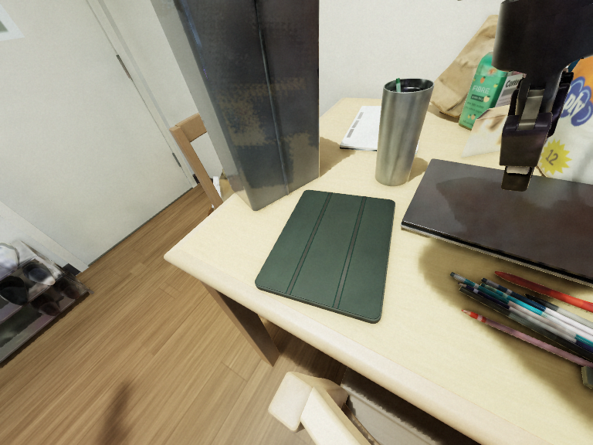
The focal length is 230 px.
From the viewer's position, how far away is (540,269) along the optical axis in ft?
1.037

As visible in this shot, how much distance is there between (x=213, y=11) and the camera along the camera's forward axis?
275 mm

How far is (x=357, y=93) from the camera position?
0.910 m

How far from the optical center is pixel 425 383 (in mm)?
254

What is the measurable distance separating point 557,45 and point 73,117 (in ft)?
6.096

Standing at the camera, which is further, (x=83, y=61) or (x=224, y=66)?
(x=83, y=61)

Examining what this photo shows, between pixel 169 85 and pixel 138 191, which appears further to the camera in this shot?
pixel 138 191

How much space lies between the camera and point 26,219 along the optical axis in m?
1.217

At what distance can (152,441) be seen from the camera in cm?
83.6

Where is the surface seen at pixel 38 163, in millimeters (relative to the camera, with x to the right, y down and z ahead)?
(-1358, -311, 1199)

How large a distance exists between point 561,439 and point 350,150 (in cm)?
59.3

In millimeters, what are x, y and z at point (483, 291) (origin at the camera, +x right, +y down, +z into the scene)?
(255, 94, 311)

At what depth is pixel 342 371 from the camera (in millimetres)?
907

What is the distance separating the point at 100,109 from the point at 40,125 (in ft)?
0.969

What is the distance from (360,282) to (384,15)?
85.1 cm

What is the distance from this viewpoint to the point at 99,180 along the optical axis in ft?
4.725

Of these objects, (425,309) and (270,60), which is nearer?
(425,309)
